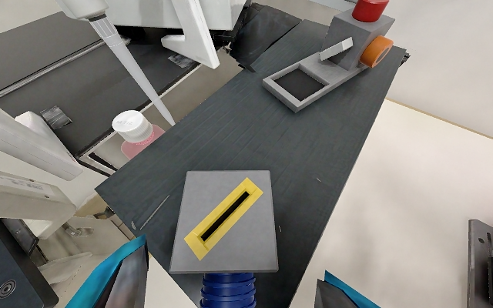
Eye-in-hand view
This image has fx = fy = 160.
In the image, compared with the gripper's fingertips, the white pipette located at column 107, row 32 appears higher.
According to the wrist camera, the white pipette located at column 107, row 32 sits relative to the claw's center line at 18.0 cm up.
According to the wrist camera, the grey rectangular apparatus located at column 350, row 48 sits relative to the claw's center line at 20.4 cm up.
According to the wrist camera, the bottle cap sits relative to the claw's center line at 8.2 cm up.
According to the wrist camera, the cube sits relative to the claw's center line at 2.4 cm up.
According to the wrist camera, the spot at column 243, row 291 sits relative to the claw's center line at 1.9 cm down.
